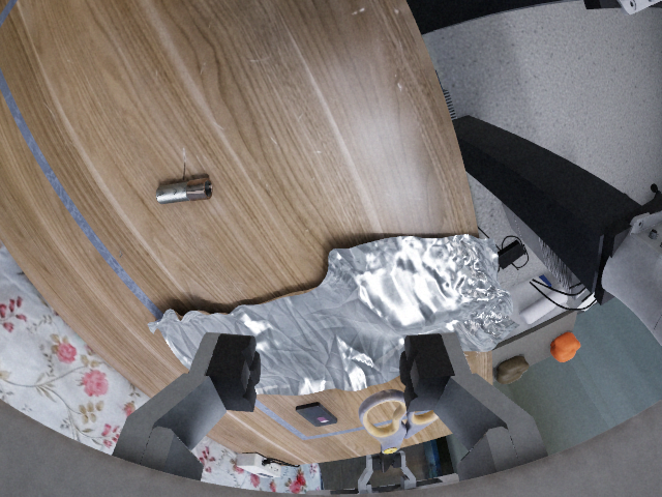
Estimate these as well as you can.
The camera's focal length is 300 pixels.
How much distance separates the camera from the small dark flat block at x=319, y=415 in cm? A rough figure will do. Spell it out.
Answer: fifty-seven centimetres
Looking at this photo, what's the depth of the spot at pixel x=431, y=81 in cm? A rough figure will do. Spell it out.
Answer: twenty-six centimetres
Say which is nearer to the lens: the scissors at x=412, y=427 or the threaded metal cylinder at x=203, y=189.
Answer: the scissors
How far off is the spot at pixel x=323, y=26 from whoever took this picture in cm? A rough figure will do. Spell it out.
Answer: twenty-three centimetres
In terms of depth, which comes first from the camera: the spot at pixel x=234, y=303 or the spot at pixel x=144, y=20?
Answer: the spot at pixel x=144, y=20
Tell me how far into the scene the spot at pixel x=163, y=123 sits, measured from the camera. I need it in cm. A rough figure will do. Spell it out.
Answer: twenty-seven centimetres
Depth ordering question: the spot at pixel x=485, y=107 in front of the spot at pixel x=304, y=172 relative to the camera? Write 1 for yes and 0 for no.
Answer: 0
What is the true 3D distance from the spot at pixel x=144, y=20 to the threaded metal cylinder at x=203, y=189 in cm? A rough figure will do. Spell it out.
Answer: twenty centimetres
